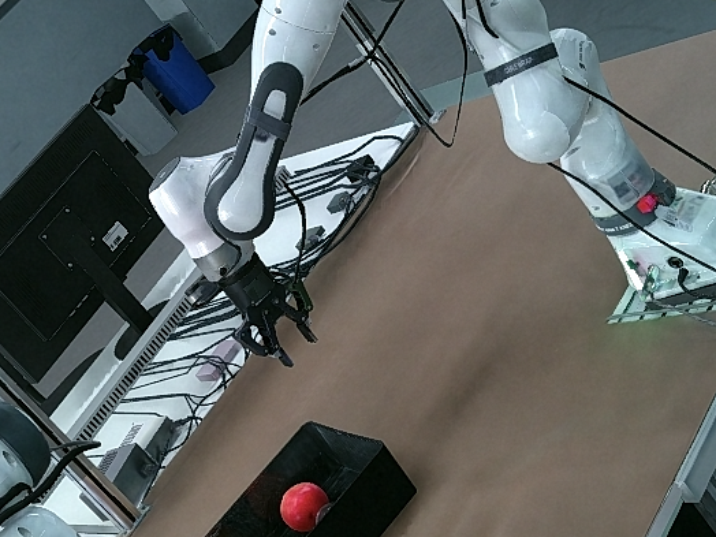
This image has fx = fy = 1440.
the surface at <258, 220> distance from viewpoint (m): 2.01
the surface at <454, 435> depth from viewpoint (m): 2.26
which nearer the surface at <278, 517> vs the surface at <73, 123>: surface at <278, 517>
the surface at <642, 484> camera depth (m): 1.90
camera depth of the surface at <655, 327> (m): 2.15
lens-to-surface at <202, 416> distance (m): 2.90
